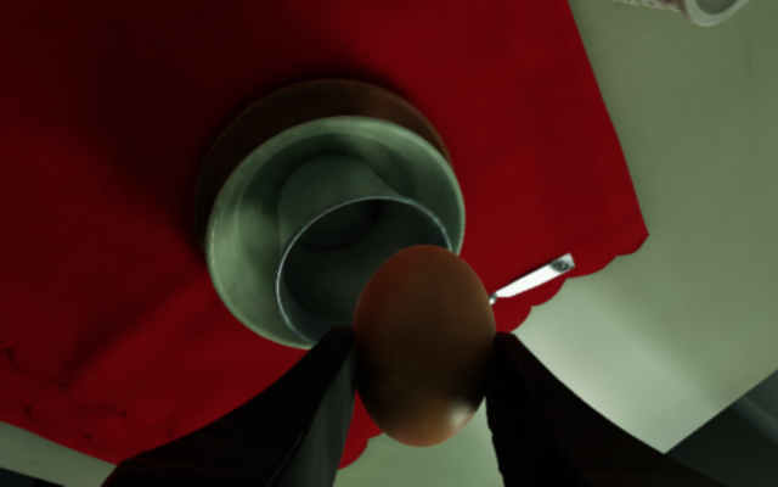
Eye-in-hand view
<question>Determine the axial distance between the fingertips and the table knife at pixel (564, 263). I need it in cm. Reply in plain English.</question>
<answer>Approx. 22.2 cm.</answer>
<question>Before grasping the table knife at pixel (564, 263), should you move the gripper right?</question>
<answer>Yep</answer>
